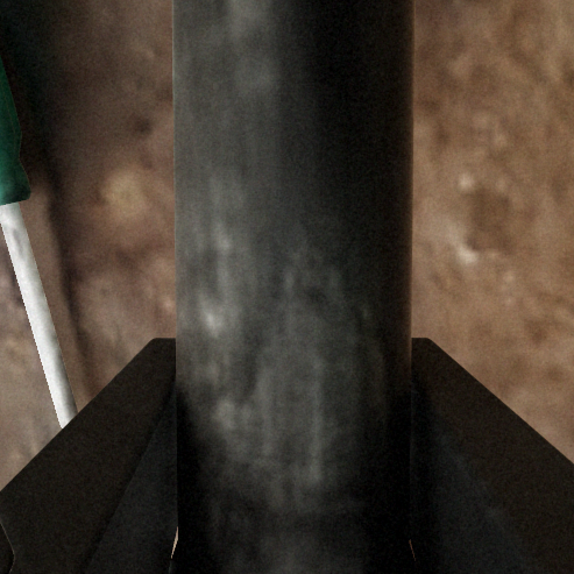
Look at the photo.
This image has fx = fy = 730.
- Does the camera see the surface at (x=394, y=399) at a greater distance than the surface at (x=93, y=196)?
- No
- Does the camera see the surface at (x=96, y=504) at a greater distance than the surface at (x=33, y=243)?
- No
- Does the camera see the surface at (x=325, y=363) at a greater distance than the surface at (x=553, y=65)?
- No
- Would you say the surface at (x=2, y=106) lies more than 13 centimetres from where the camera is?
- Yes
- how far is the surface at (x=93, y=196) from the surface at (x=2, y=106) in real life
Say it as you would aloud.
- Four centimetres
